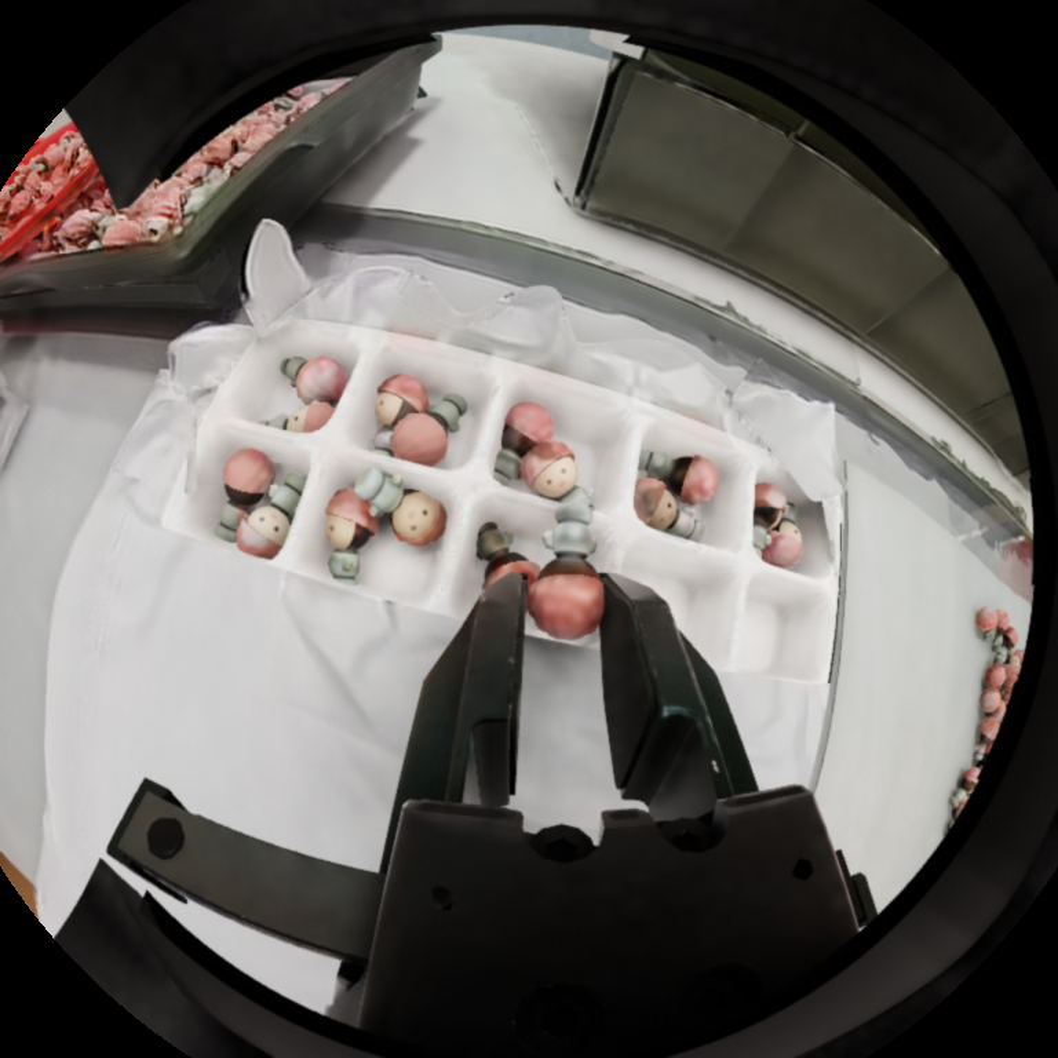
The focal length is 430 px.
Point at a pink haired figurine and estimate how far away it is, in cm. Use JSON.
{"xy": [576, 610], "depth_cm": 9.4}
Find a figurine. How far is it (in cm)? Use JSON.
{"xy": [327, 375], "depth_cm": 13.1}
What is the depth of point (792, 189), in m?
0.138
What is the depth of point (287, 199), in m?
0.143
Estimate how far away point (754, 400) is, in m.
0.137
